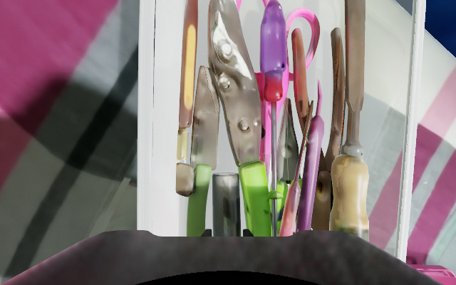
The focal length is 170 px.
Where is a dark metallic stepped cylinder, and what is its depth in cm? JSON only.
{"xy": [221, 226], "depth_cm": 12.1}
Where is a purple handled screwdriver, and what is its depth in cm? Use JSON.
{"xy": [273, 30], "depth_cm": 11.9}
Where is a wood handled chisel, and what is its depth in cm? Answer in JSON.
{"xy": [353, 161], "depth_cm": 11.7}
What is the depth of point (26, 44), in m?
0.120
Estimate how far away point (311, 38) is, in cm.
14.7
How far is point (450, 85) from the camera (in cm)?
18.0
